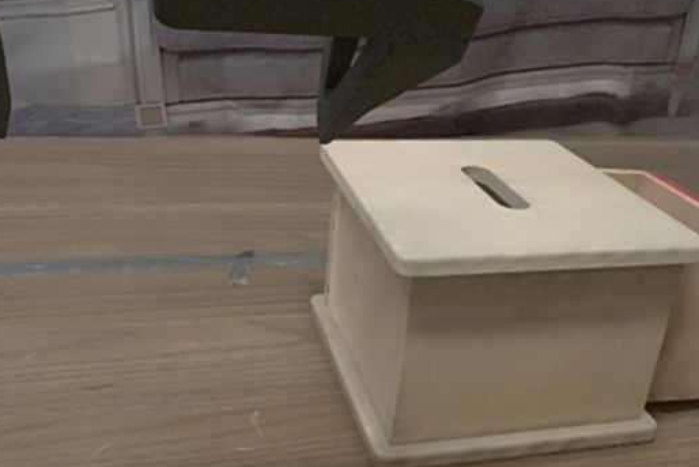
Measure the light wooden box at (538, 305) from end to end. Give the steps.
True size ≈ 20.4 cm
Endpoints: (310, 305), (672, 305)
Size in pixels = 672 - 310 = 362 px
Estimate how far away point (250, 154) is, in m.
0.74
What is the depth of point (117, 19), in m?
0.71
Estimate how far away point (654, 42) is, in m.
0.84
